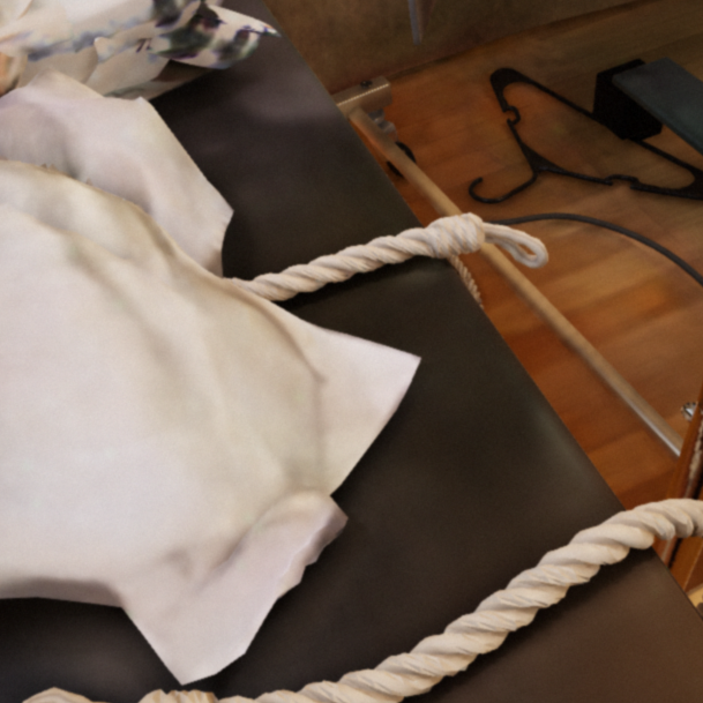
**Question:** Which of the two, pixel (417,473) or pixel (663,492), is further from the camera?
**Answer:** pixel (663,492)

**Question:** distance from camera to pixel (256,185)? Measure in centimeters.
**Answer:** 36.0 cm

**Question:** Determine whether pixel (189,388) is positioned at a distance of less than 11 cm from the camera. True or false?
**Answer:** false

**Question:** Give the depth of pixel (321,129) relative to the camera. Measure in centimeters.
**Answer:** 38.1 cm

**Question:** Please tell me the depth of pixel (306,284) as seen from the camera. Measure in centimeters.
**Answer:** 30.1 cm

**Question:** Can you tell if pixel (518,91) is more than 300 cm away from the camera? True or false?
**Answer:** false

